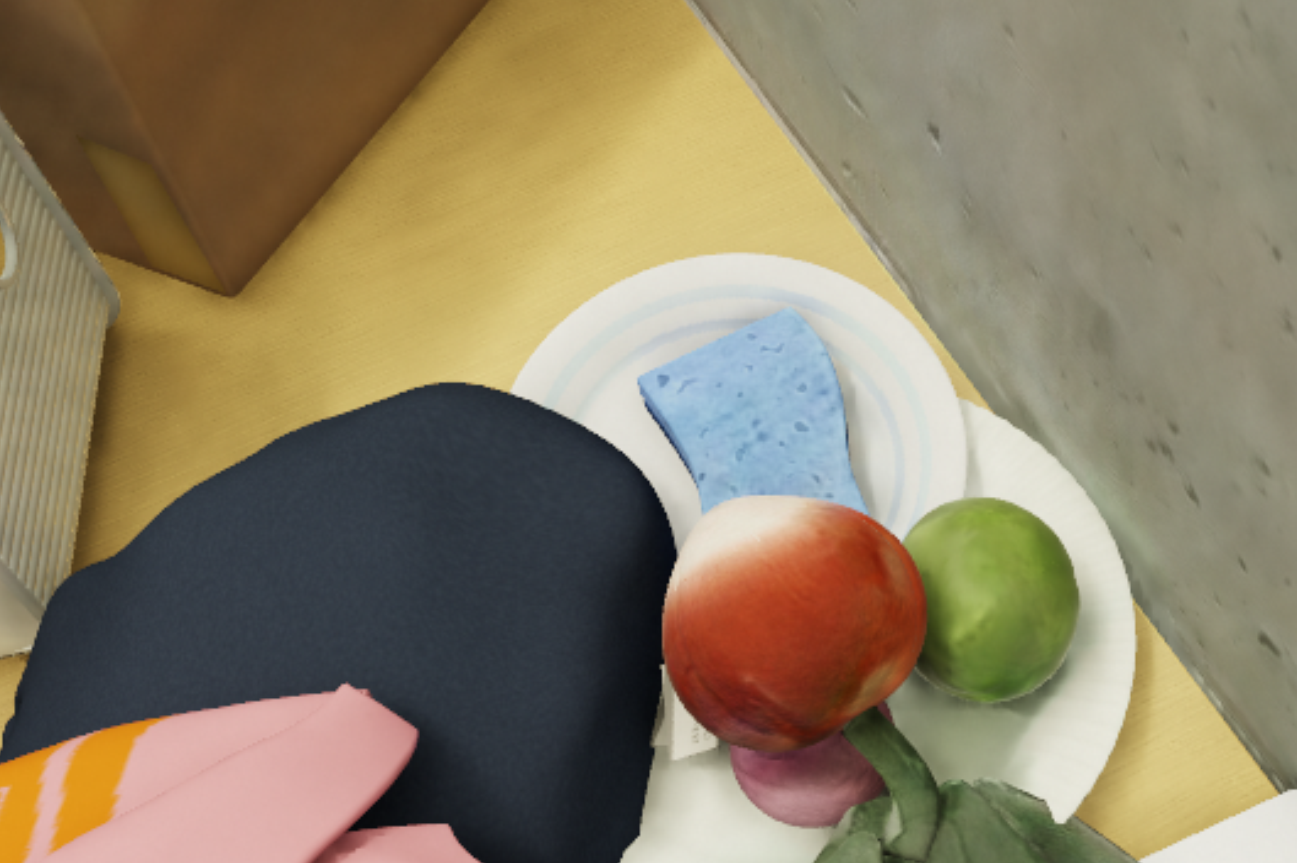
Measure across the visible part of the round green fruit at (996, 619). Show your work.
Physical size ≈ 6.6 cm
Edge pixels: (984, 497), (1004, 700)
Apparent size = √((1004 − 984)² + (700 − 497)²) = 204 px
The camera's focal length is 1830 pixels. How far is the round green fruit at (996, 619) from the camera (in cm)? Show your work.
Depth = focal length × physical size ÷ apparent size = 1830 × 6.6 ÷ 204 = 59.2 cm
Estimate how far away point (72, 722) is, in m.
0.576
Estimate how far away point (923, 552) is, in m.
0.591
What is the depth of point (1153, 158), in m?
0.485
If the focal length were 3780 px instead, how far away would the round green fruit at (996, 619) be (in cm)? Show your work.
Depth = focal length × physical size ÷ apparent size = 3780 × 6.6 ÷ 204 = 122.3 cm
